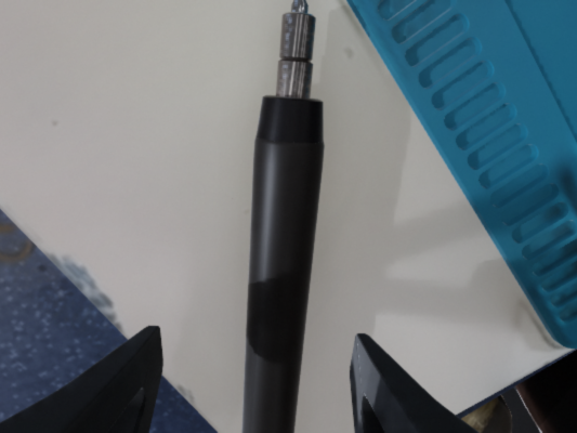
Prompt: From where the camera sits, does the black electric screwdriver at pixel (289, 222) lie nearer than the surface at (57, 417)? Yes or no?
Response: no

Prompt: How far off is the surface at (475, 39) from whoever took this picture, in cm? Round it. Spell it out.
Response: ten centimetres

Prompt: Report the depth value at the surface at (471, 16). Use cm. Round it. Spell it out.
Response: ten centimetres

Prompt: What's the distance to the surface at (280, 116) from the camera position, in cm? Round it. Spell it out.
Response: ten centimetres

